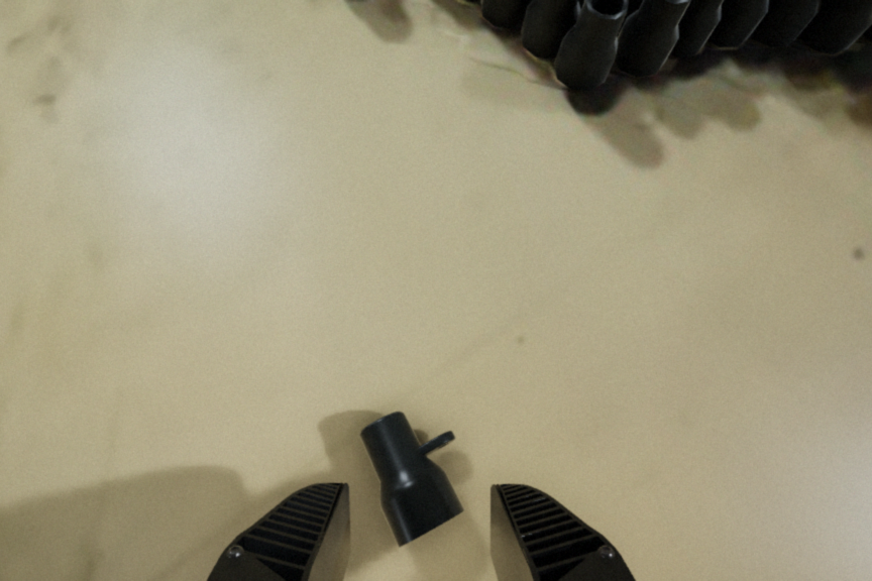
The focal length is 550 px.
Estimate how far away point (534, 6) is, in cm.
25.7
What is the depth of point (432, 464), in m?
0.197
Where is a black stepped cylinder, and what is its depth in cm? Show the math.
Location: (406, 501)
Endpoints: (400, 411), (434, 528)
Span in pixels = √((434 - 400)² + (528 - 411)²) = 122 px
Actual span ≈ 4.2 cm
Depth = focal length × actual span / span in pixels = 550 × 4.2 / 122 = 18.9 cm
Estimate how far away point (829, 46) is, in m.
0.269
